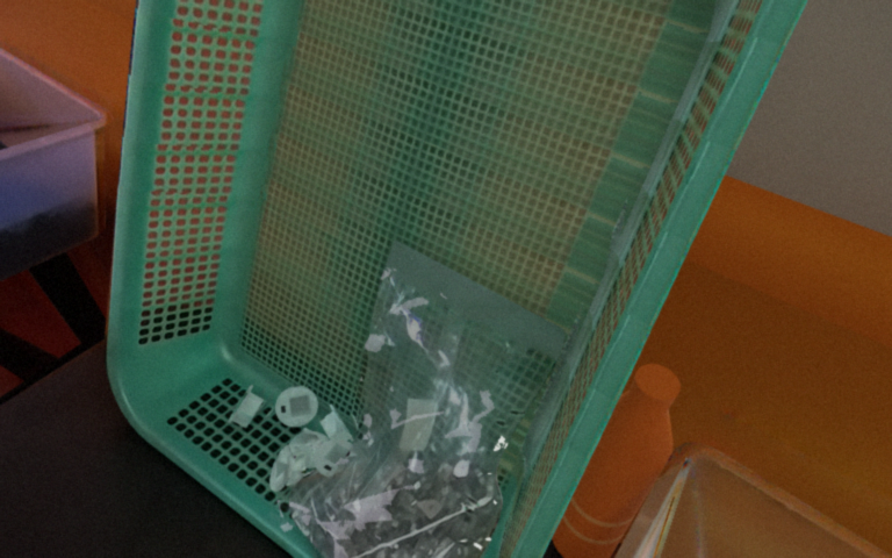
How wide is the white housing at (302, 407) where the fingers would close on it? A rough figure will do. Just about 4 centimetres.
